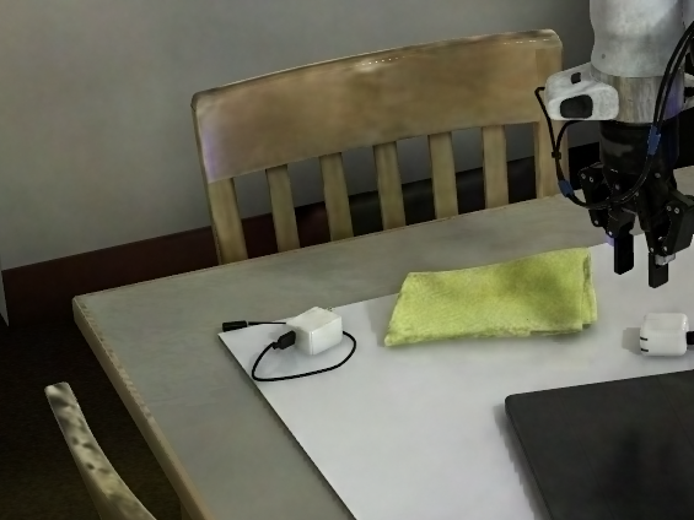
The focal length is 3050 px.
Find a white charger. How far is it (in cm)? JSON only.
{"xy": [674, 325], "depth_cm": 303.4}
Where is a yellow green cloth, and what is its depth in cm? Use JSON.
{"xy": [509, 302], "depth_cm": 310.4}
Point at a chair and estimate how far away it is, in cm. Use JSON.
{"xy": [493, 101], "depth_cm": 348.8}
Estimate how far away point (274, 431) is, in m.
2.98
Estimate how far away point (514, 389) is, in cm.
300.5
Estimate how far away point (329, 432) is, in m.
2.96
